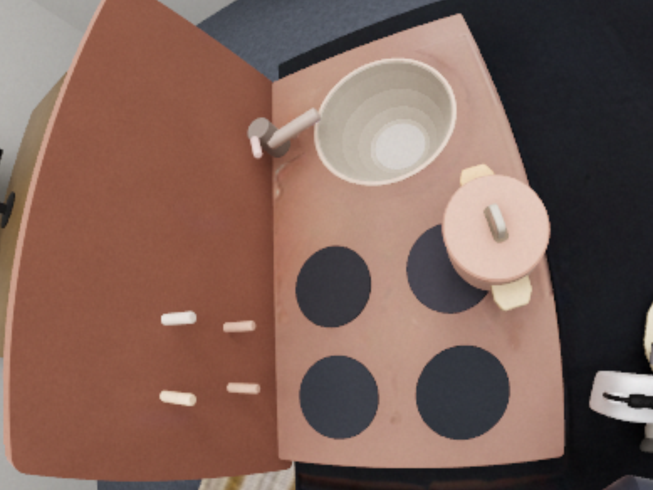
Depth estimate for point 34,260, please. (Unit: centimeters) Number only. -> 20.9
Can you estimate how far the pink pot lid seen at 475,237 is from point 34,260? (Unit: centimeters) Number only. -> 35.1
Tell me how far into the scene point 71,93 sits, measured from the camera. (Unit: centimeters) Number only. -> 25.1
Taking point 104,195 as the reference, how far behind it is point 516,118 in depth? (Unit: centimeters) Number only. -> 15.2
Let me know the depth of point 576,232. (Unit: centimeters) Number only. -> 36.5
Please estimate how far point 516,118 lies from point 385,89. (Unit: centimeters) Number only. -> 20.4
